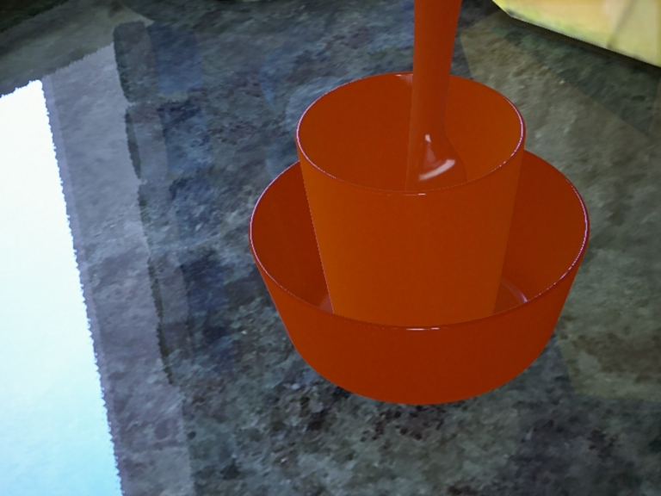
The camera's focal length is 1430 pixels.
**what depth is the point at <650, 3> at
Report lengths in millimetres. Just the number.**
655

**How far into the scene is the point at <635, 55>, counting from the camera (millimetres)? Just the number.**
676

**Next, the distance between the point at <558, 23> and the point at <590, 40>. Report lengths in millimetres. Just the number.**
19

**what is distance of the point at <604, 42> to the camera
Report lengths in millimetres. Just the number.**
685

